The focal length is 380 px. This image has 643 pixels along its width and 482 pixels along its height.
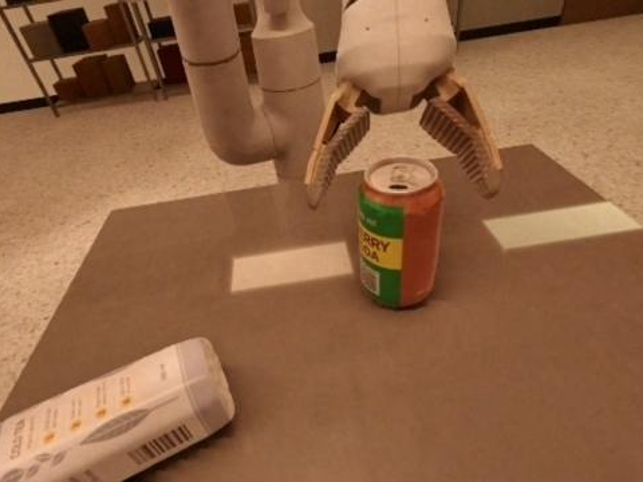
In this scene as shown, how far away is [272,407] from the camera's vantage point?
28.4cm

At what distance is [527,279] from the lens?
0.36 meters

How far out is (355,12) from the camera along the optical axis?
0.949ft

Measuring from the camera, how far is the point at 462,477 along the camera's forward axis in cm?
23.9

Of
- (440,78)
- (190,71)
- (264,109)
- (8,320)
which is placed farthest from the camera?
(8,320)

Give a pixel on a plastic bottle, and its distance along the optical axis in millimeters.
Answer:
[121, 437], 225 millimeters

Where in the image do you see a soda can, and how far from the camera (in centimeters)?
(401, 213), 27.6 centimeters

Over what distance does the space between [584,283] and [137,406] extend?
1.224 feet

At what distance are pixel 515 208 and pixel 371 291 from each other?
0.716 feet

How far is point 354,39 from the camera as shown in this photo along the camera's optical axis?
0.29m

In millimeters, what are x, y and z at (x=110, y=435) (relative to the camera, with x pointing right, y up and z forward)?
(-127, -117, 223)

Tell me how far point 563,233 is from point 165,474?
418mm

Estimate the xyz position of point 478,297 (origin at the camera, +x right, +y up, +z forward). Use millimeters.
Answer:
(141, -51, 347)

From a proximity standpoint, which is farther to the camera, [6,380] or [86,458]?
[6,380]

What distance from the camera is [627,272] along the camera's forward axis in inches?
13.93

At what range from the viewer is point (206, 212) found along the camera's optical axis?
503 millimetres

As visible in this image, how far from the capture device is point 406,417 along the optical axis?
0.27m

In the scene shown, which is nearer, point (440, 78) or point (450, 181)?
point (440, 78)

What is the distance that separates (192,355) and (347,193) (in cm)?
30.9
